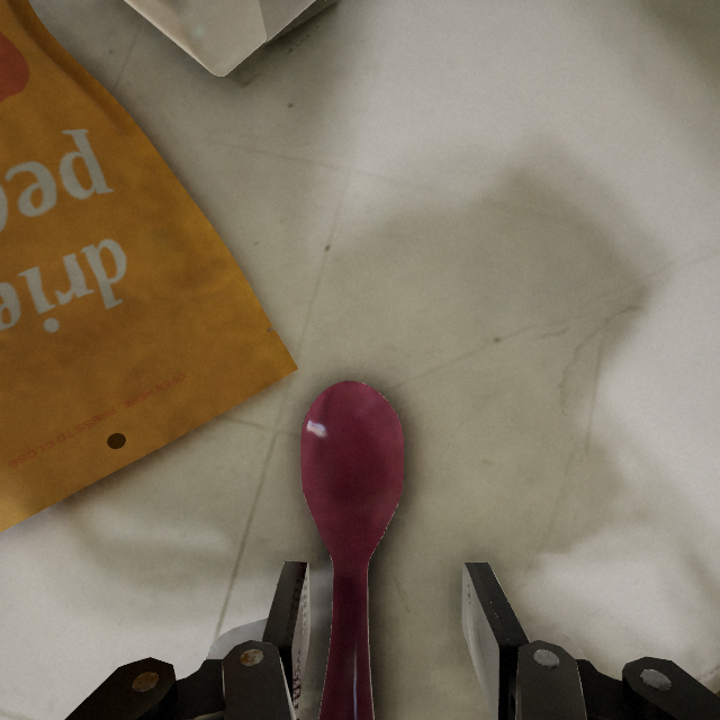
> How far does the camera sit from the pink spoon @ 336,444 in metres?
Roughly 0.173 m.
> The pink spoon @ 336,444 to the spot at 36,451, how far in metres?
Approximately 0.100 m.
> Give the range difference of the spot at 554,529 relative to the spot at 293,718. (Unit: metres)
Something like 0.085 m.
